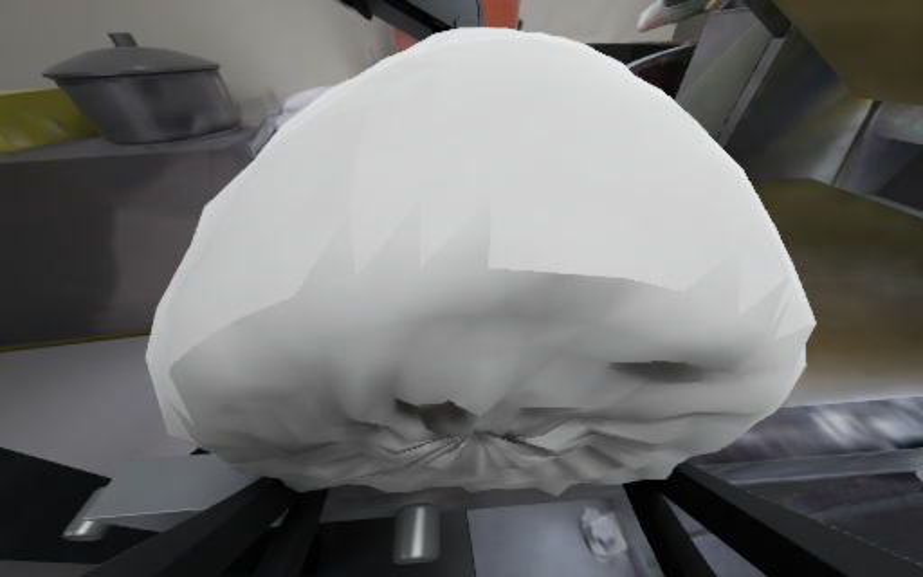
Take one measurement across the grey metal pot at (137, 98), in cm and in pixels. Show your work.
Real size ≈ 29.3 cm
Edge pixels: (125, 146), (157, 48)
Size in the image = √((157 - 125)² + (146 - 48)²) = 103 px
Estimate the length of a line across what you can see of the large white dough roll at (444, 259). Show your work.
Real size ≈ 8.4 cm
Edge pixels: (184, 256), (793, 265)
Size in the image = √((793 - 184)² + (265 - 256)²) = 609 px
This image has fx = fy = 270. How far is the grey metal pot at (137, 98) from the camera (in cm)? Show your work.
Distance from the camera = focal length × real size / size in the image = 270 × 29.3 / 103 = 76.8 cm
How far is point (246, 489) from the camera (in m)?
0.066
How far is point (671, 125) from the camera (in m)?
0.045
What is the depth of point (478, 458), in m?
0.065
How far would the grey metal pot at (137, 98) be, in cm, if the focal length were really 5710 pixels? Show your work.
Distance from the camera = focal length × real size / size in the image = 5710 × 29.3 / 103 = 1624.3 cm
